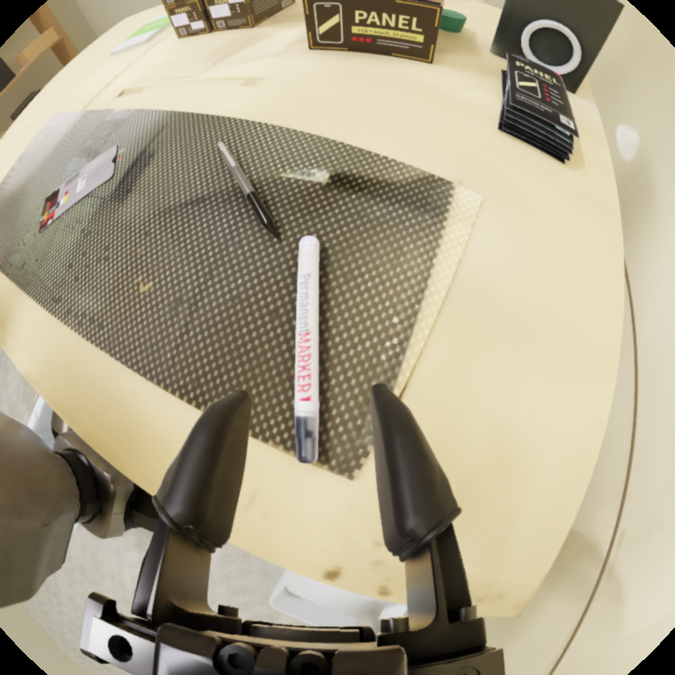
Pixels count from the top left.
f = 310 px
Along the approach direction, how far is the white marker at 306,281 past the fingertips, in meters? approx. 0.114 meters
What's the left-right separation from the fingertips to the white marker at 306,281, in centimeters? 1.2 centimeters to the left
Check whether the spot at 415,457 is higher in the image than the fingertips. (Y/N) N
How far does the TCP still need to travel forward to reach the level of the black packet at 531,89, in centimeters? approx. 28.7 centimeters
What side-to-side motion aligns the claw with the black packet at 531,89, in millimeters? 232 millimeters to the right
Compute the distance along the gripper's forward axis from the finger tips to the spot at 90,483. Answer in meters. approx. 0.008 meters
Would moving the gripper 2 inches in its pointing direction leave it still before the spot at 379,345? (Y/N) Y
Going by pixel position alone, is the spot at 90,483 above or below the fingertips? below
